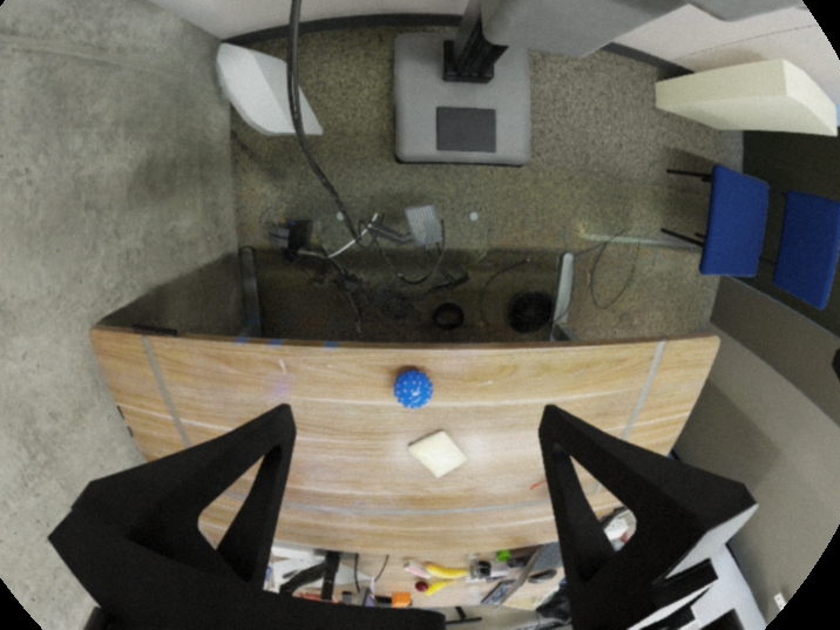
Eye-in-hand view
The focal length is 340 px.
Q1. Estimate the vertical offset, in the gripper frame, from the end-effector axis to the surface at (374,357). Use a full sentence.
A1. For the arm to point straight at the surface at (374,357), its up/down shift in the end effector's frame is 0.215 m down.

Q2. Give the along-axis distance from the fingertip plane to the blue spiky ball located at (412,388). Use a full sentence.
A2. In the gripper's forward direction, the gap from the tips to the blue spiky ball located at (412,388) measures 0.334 m.

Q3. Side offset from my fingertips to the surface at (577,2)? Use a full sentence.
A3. To line the gripper up with the surface at (577,2), it needs to move 0.163 m to the right.

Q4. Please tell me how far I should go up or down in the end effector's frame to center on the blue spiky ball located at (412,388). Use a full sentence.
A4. The TCP, moving up or down in the end effector's frame to center on the blue spiky ball located at (412,388), needs to go 0.239 m down.

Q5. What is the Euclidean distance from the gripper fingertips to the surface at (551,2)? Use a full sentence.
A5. The Euclidean distance from the gripper fingertips to the surface at (551,2) is 0.390 m.

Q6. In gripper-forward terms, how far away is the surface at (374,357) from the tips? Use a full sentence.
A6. The forward offset of the surface at (374,357) from the gripper's fingertips along the gripper's pointing direction is 0.386 m.

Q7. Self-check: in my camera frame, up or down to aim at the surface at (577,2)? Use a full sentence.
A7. To line up on the surface at (577,2), the camera view shows the gripper should go up.

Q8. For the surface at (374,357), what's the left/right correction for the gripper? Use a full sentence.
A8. The lateral offset of the surface at (374,357) from the gripper fingertips is 0.065 m to the left.

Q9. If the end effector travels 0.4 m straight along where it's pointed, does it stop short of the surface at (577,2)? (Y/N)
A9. N.

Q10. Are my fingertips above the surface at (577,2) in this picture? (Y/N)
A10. N.

